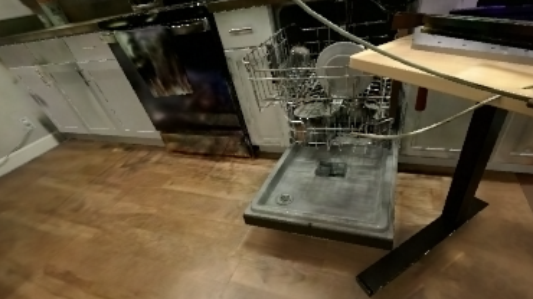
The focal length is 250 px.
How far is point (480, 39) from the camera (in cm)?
39.5
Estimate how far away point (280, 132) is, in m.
1.551
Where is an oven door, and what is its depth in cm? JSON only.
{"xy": [185, 86], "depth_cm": 145.3}
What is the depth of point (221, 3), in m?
1.167
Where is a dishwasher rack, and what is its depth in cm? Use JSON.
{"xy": [271, 53], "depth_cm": 103.6}
